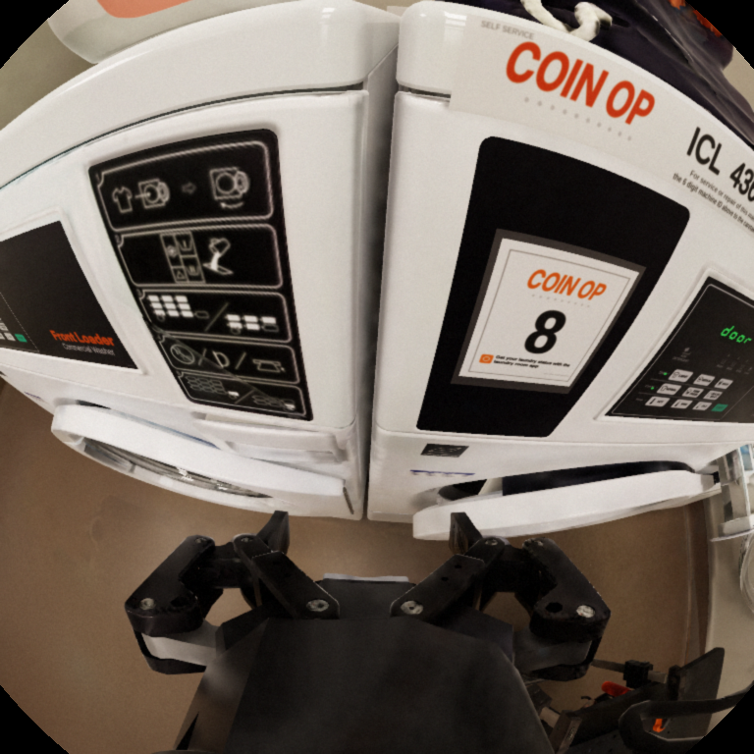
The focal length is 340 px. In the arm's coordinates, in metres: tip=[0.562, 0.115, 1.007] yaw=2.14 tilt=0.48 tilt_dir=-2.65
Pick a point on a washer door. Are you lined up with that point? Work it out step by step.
Washer door: at (552, 509)
Going straight down, the gripper lands at: (364, 543)
Gap right in the picture ≈ 0.208 m
Gap up in the picture ≈ 0.012 m
Picture right, in the arm's axes = (cos(yaw), sin(yaw)) = (cos(2.14), sin(2.14)) = (-0.539, 0.842)
Picture up, in the arm's axes = (-sin(yaw), cos(yaw)) = (-0.842, -0.539)
Move = gap right * picture right + gap up * picture up = 0.208 * (-0.539, 0.842) + 0.012 * (-0.842, -0.539) = (-0.122, 0.169) m
Target = tip + move = (0.562, 0.115) + (-0.122, 0.169) = (0.440, 0.284) m
Length of the move = sqrt((-0.122)^2 + 0.169^2) = 0.208 m
Lined up (within 0.02 m)? 0.208 >= 0.02, so no
